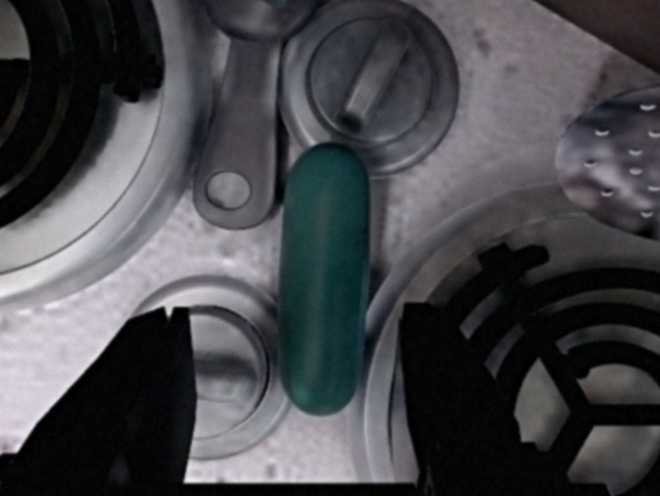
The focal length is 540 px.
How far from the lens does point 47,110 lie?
0.145 m

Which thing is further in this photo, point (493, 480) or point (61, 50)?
point (61, 50)

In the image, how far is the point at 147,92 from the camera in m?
0.156

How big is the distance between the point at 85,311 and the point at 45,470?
92 mm

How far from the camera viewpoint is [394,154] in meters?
0.159

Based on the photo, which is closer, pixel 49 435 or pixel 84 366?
pixel 49 435

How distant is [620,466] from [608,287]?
0.056 m

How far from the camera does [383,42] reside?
144 millimetres

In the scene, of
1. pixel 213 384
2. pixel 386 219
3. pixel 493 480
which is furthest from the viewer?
pixel 386 219

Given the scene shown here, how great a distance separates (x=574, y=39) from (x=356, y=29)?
6.9cm

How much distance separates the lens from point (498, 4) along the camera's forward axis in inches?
6.53

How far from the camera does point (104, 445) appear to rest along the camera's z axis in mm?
78

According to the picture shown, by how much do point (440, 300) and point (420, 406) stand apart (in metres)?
0.073

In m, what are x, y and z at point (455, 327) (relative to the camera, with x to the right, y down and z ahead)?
(0.024, 0.015, 0.105)

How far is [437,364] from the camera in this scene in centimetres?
9.6

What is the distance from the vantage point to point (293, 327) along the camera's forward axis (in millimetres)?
140

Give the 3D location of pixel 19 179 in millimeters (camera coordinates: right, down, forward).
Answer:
(-89, -20, 154)
